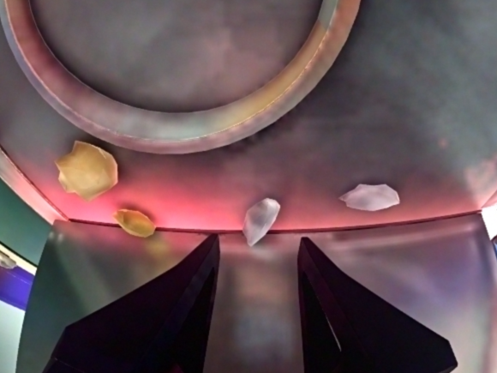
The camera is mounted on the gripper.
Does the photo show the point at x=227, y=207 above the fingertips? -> Yes
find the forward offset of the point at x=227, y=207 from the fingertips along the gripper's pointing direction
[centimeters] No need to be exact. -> ~1 cm
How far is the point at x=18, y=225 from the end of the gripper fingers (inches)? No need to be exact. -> ~11 in
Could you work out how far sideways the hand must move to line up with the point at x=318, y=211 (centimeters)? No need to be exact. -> Right 3 cm
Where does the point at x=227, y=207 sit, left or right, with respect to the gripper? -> Left
